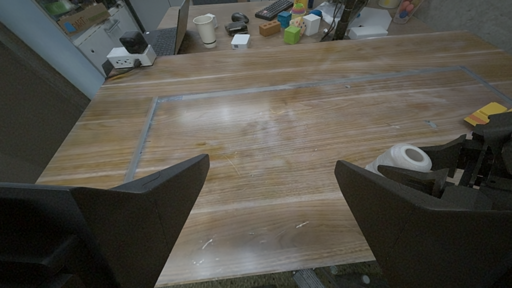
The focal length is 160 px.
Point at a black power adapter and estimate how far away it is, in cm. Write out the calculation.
Position in the image: (131, 45)
Endpoints: (126, 31), (142, 53)
Size in pixels = √((142 − 126)² + (53 − 31)²) = 27 px
Actual size ≈ 9.7 cm
Distance from the camera = focal length × actual size ÷ size in pixels = 160 × 9.7 ÷ 27 = 57.5 cm
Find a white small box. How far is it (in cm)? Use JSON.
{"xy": [245, 42], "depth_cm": 74.3}
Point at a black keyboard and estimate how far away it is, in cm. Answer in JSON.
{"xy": [264, 13], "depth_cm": 93.1}
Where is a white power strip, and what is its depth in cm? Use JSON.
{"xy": [128, 61], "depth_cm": 59.1}
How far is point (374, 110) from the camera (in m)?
0.45
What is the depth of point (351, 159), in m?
0.37
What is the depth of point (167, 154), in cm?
39.8
